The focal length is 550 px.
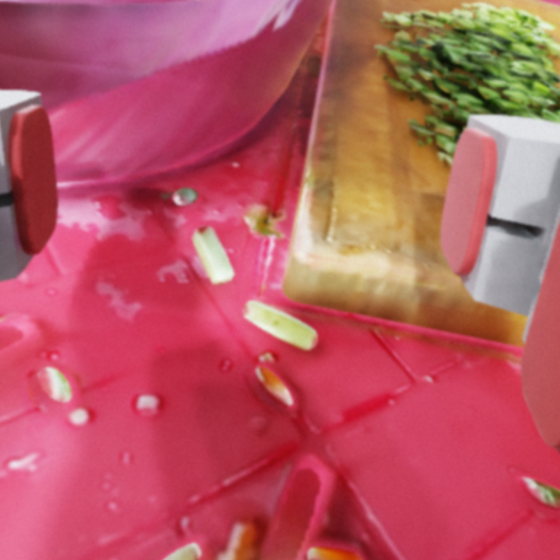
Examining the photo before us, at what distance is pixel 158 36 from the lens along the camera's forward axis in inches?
6.96

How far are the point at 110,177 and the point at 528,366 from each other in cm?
19.5

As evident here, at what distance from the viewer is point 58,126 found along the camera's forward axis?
19.3 cm

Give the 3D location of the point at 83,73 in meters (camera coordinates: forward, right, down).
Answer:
(0.176, -0.065, -0.068)

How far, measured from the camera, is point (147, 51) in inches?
7.06

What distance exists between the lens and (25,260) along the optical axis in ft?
0.383

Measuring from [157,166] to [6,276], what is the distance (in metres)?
0.140

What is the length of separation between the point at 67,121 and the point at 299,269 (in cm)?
9.9

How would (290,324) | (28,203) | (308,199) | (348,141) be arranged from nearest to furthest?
(28,203)
(290,324)
(308,199)
(348,141)

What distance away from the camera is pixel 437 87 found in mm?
305

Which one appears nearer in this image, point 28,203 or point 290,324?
point 28,203

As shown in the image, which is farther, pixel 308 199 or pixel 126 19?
pixel 308 199

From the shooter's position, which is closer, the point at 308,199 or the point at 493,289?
the point at 493,289

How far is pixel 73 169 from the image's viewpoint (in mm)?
216

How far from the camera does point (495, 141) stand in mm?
114

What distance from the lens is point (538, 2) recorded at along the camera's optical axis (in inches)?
17.55

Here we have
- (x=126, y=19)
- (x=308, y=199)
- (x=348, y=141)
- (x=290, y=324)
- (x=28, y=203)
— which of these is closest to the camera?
(x=28, y=203)

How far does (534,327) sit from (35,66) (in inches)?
6.38

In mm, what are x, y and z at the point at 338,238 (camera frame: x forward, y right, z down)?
(204, 21, -16)

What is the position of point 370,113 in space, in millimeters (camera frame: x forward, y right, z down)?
(272, 44, -82)

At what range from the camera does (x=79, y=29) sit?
0.533 feet

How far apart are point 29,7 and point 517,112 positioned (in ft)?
0.706

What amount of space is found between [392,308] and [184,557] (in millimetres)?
115
